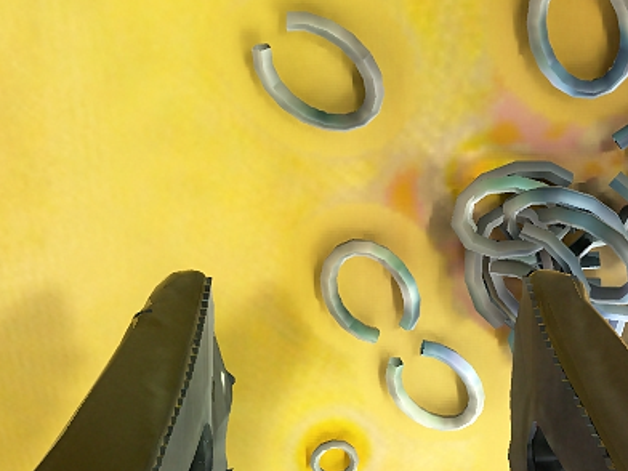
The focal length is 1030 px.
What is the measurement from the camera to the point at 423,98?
0.142 metres

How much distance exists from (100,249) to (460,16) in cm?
6.3

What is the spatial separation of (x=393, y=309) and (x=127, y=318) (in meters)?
0.042

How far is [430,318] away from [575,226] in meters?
0.029

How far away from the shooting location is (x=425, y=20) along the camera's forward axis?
13.6cm

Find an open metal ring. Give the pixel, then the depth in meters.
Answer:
(298,108), 0.140 meters

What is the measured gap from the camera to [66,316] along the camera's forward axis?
6.37 inches

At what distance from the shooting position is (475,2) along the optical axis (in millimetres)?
135

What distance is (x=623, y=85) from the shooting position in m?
0.141

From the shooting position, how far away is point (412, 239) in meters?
0.154

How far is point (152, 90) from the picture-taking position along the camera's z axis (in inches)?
5.57

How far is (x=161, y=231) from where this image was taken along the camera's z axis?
0.154 meters

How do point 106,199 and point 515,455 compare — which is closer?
point 515,455

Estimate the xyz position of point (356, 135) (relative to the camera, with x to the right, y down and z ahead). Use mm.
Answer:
(6, -14, 145)

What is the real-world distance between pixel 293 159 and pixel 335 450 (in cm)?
5.7

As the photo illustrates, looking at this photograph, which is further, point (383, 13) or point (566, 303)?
point (383, 13)

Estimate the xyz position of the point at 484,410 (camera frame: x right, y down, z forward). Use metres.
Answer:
(0.029, 0.029, 0.172)

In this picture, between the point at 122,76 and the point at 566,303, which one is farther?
the point at 122,76
